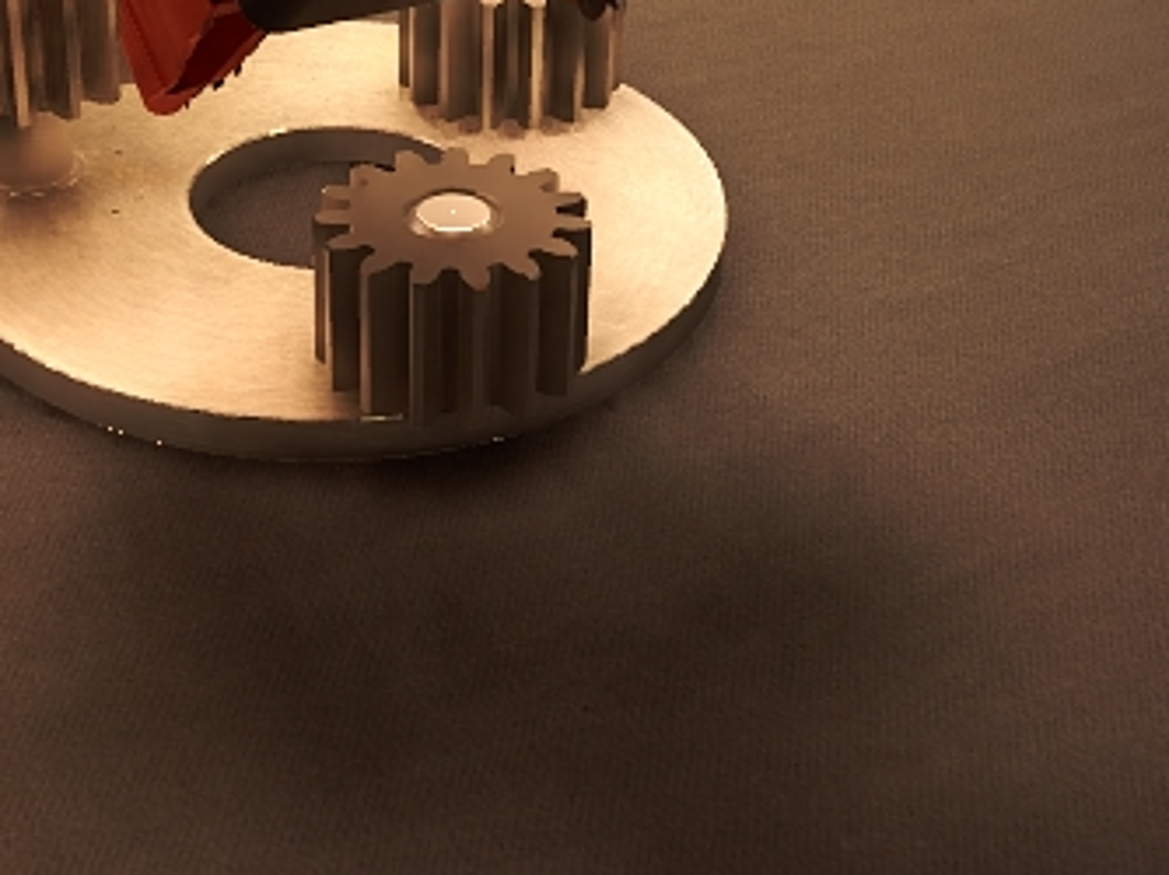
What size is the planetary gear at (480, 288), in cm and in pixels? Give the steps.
Real span ≈ 4.2 cm
Edges: (315, 288), (591, 288)
Span in the image = 591 - 315 = 276 px
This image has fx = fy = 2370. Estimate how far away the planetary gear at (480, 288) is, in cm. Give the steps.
Distance from the camera = focal length · real span / span in the image = 2370 · 4.2 / 276 = 36.1 cm
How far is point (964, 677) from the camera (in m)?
0.322
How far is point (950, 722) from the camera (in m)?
0.314
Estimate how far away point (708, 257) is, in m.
0.399
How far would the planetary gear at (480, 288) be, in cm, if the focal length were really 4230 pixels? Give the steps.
Distance from the camera = focal length · real span / span in the image = 4230 · 4.2 / 276 = 64.4 cm
